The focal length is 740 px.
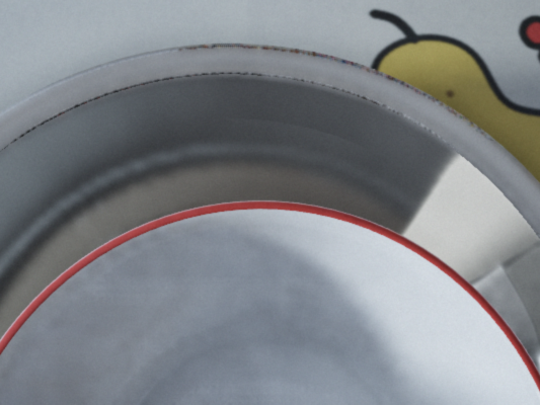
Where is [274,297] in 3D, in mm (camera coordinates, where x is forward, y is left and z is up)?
(129, -1, -17)

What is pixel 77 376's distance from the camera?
120mm

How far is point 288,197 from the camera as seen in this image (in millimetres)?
163

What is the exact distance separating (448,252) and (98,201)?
7.4 cm

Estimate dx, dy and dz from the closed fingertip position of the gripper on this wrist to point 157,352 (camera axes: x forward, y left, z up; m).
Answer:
(0.019, 0.018, 0.008)

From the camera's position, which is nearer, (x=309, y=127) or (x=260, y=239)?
(x=260, y=239)

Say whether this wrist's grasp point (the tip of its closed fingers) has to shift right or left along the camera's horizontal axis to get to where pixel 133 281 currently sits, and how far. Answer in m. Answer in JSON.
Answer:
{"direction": "left", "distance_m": 0.020}

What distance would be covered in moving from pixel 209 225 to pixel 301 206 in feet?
0.046

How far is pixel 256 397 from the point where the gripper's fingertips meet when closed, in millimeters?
19

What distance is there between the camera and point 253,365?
131mm

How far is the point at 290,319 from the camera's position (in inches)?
5.16

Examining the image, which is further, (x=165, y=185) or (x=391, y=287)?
(x=165, y=185)

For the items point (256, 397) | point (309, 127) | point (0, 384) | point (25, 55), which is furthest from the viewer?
point (25, 55)

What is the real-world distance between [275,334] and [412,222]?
42 millimetres

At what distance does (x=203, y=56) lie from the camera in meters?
0.150

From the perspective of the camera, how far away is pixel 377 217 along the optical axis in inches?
6.23

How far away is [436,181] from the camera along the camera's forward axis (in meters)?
0.149

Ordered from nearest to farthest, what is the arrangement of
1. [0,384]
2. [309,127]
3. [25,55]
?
[0,384] < [309,127] < [25,55]

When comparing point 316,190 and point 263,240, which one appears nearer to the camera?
point 263,240

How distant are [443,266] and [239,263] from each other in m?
0.034

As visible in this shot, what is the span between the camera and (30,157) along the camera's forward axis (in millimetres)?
147

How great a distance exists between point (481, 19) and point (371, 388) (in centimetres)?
10.2

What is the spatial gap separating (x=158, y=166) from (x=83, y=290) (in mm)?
53

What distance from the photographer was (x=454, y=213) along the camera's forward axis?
149 mm

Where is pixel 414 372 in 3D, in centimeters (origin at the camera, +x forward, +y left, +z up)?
(12.5, -2.5, -2.9)

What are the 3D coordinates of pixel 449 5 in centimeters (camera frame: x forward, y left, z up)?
(18.5, -4.5, 5.0)
